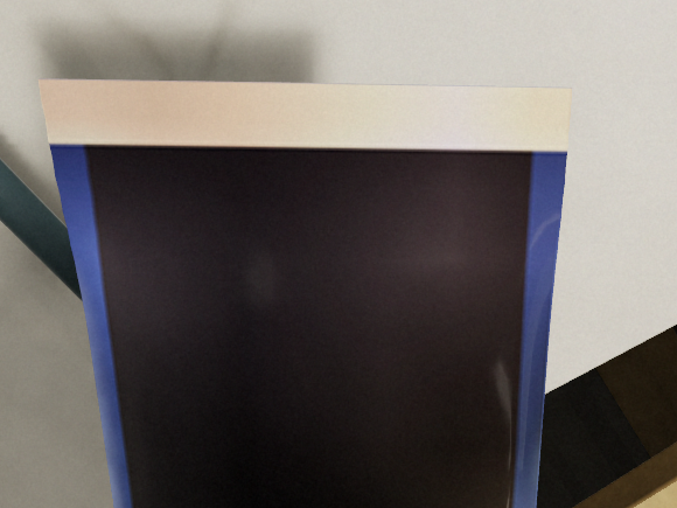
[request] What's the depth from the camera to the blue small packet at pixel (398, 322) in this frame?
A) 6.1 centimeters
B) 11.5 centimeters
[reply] B
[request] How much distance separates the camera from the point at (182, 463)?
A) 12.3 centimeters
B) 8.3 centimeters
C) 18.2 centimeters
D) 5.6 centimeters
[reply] A
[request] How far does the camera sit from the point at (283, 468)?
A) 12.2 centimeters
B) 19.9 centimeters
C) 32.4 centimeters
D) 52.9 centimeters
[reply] A
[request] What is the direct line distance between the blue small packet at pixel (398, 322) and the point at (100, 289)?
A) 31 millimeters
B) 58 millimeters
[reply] A
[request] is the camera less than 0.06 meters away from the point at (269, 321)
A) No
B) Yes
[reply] A
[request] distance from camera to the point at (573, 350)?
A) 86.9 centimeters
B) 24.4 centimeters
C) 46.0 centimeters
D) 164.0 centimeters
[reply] B
